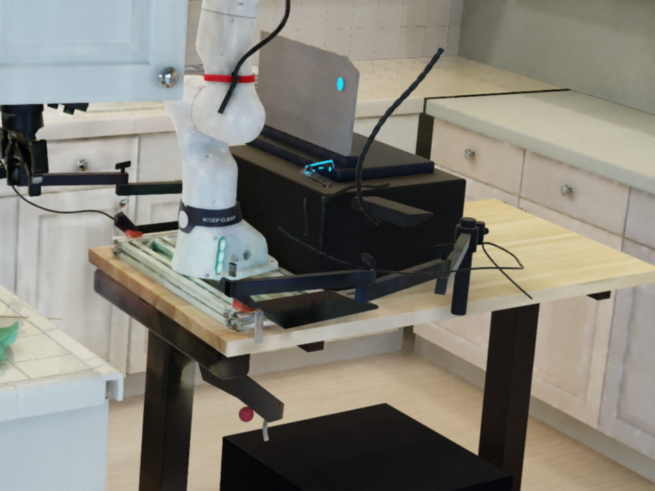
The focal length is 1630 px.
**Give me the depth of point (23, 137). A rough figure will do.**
2.8 metres

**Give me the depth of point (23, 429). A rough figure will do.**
2.7 metres

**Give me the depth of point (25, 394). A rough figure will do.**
2.7 metres

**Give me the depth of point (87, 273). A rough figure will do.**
4.7 metres

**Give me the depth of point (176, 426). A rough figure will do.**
3.4 metres

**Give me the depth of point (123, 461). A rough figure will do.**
4.6 metres

